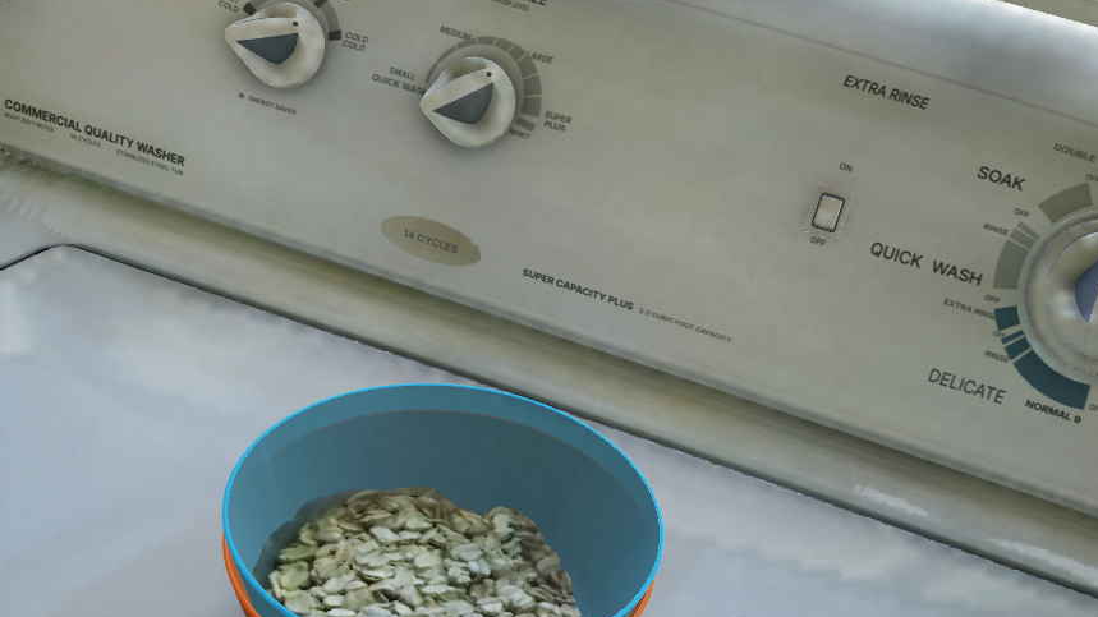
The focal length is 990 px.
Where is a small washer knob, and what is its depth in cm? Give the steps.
Position in the image: (284, 54)
Edges: (257, 12), (309, 77)
Size in pixels = sqrt((309 - 257)^2 + (77 - 12)^2) = 83 px
Physical size: about 3.8 cm
Depth = focal length * physical size / size in pixels = 990 * 3.8 / 83 = 45.3 cm
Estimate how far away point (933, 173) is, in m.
0.420
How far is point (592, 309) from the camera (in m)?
0.446
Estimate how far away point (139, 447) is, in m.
0.353
